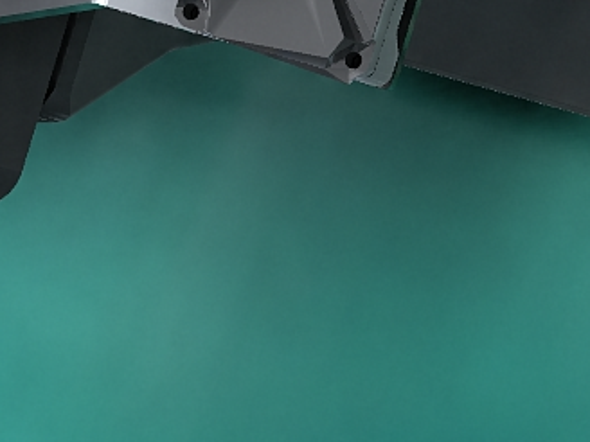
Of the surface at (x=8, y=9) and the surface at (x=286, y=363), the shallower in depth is the surface at (x=8, y=9).
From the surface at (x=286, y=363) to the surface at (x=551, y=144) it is 53 millimetres.
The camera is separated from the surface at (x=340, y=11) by 592 millimetres.
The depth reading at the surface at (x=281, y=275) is 736 millimetres.
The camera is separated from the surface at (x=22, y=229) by 737 millimetres.
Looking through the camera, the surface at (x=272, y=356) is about 732 millimetres away.
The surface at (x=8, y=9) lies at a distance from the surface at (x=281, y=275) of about 121 millimetres.
